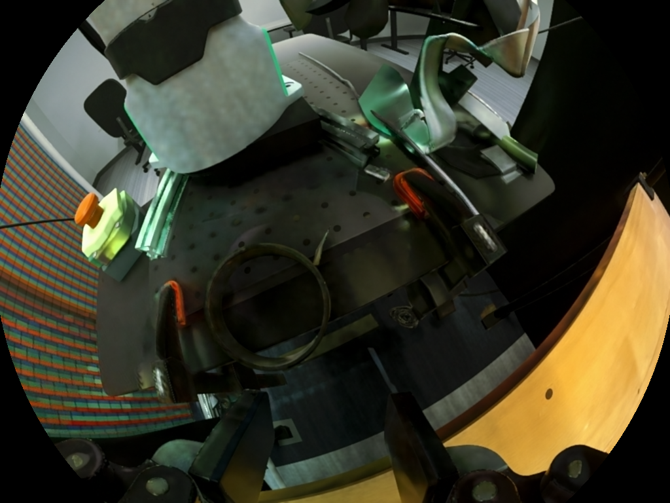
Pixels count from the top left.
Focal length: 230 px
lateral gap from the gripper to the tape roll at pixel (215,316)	left by 81mm
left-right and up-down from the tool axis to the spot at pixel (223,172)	left by 97mm, then up by 126mm
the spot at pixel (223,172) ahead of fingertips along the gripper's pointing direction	121mm
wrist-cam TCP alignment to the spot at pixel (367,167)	right by 31mm, then up by 130mm
